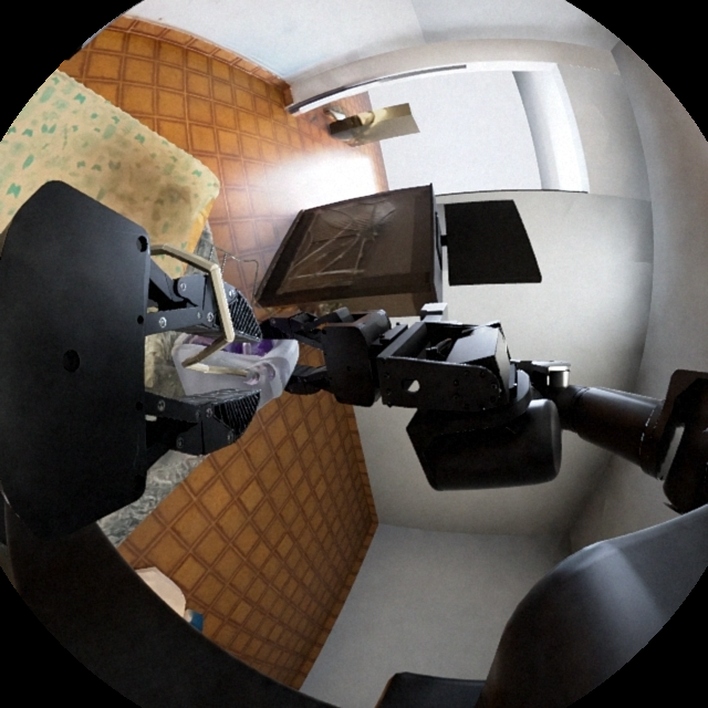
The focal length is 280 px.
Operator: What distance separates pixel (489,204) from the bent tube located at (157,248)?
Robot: 186.3 cm
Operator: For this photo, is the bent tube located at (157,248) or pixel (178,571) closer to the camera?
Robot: The bent tube located at (157,248)
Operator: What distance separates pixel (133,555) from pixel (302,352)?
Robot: 165.6 cm
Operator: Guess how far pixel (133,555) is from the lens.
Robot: 71.3 cm
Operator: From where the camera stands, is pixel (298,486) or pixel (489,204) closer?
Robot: Pixel (489,204)
